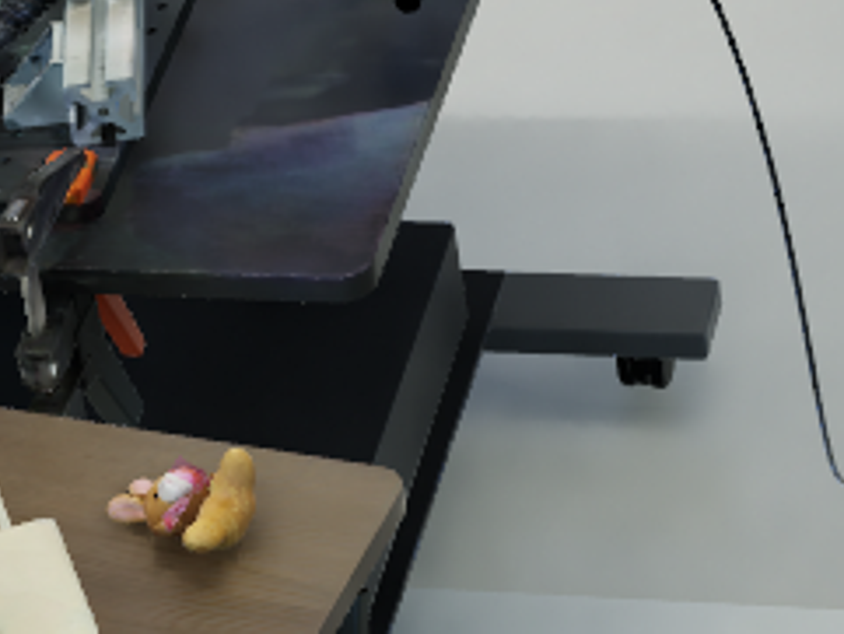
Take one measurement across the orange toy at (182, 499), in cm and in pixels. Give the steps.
True span ≈ 4.4 cm
Edge pixels: (177, 459), (189, 549)
Apparent span = √((189 - 177)² + (549 - 459)²) = 91 px
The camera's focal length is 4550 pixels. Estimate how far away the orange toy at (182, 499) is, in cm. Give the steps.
Distance = focal length × true span / apparent span = 4550 × 4.4 / 91 = 220.0 cm
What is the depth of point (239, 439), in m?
3.149
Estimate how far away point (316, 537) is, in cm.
224.7
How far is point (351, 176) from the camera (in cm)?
244.4
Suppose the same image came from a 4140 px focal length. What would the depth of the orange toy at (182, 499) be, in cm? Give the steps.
Distance = focal length × true span / apparent span = 4140 × 4.4 / 91 = 200.2 cm
